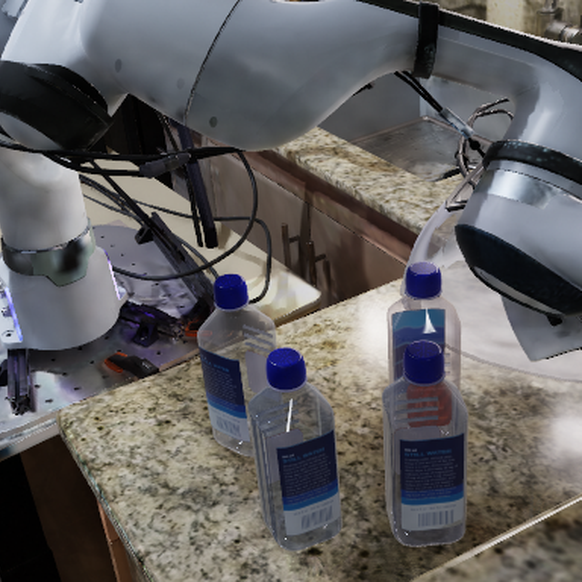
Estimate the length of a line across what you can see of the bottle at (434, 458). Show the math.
Physical size ≈ 6.4 cm
Edges: (385, 460), (466, 457)
Size in pixels = √((466 − 385)² + (460 − 457)²) = 81 px
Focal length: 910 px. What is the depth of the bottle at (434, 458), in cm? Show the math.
Depth = focal length × physical size / size in pixels = 910 × 6.4 / 81 = 71.9 cm
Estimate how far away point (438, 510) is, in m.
0.734
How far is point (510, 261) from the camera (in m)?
0.629
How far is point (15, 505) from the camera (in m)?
1.239
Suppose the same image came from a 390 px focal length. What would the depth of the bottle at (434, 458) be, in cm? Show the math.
Depth = focal length × physical size / size in pixels = 390 × 6.4 / 81 = 30.8 cm
